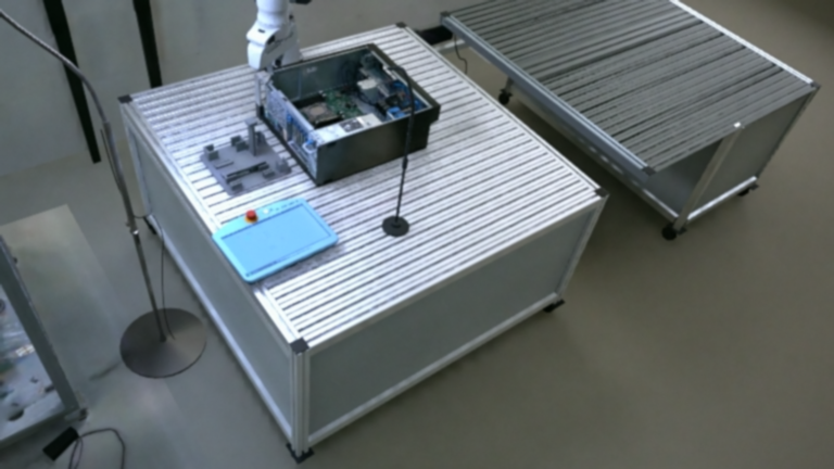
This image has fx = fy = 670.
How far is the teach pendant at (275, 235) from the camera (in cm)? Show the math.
Actual size ≈ 29.8 cm
Endpoints: (227, 258), (319, 215)
Size in pixels = √((319 - 227)² + (258 - 215)²) = 102 px
Depth = focal length × actual size / size in pixels = 670 × 29.8 / 102 = 195.7 cm
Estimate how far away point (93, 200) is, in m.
2.86
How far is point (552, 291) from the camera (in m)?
2.61
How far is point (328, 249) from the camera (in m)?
1.95
